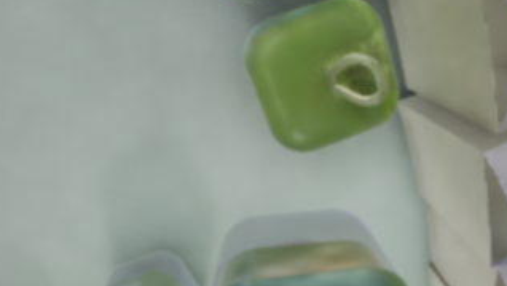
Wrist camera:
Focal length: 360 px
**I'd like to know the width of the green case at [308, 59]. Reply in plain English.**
The green case at [308, 59] has a width of 0.044 metres.

